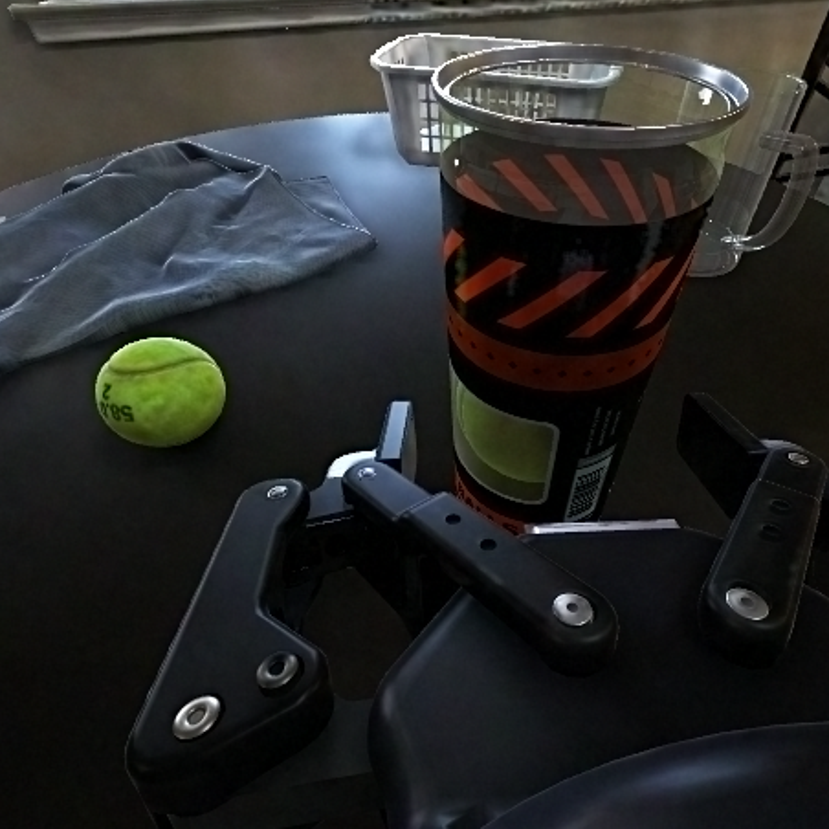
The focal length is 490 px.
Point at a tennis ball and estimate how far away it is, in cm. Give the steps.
Pixel: (176, 375)
Edges: (160, 337), (160, 447)
Span in pixels = 447 − 337 = 110 px
Real span ≈ 6.4 cm
Depth = focal length × real span / span in pixels = 490 × 6.4 / 110 = 28.5 cm
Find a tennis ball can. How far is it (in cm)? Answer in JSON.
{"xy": [541, 160], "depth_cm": 10.1}
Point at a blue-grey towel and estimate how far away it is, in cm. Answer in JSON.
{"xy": [265, 239], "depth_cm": 47.1}
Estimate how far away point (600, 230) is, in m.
0.11
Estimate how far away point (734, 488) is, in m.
0.13
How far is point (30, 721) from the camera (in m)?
0.21
